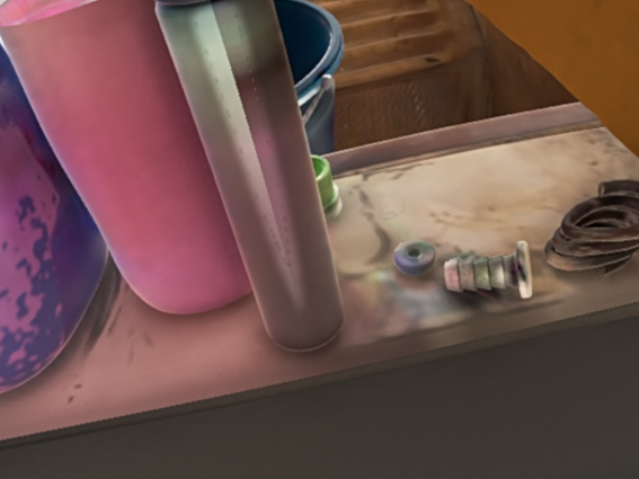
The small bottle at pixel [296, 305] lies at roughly 24.2 cm from the camera.
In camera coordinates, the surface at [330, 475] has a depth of 30.0 cm.
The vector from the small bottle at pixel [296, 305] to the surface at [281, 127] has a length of 7.3 cm.
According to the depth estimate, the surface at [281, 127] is 19.8 cm from the camera.
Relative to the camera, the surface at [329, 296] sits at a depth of 24.9 cm.
